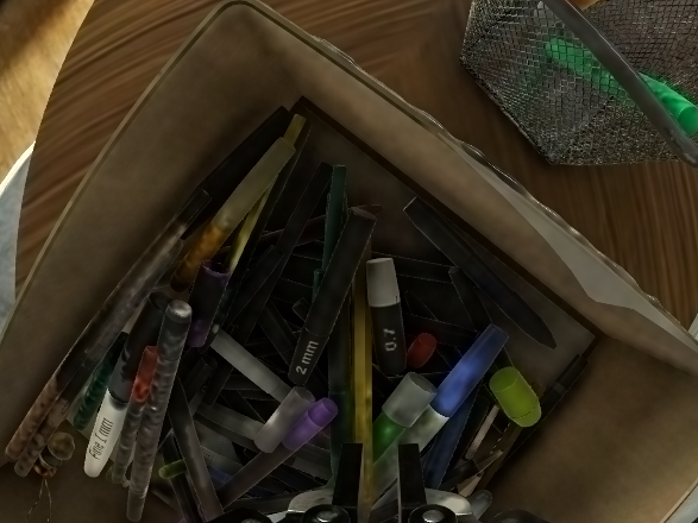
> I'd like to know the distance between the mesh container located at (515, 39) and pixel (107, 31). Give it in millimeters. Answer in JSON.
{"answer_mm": 213}
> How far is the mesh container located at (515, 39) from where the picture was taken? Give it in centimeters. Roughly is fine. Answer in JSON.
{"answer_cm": 19}
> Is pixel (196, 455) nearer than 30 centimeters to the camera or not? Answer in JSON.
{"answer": true}
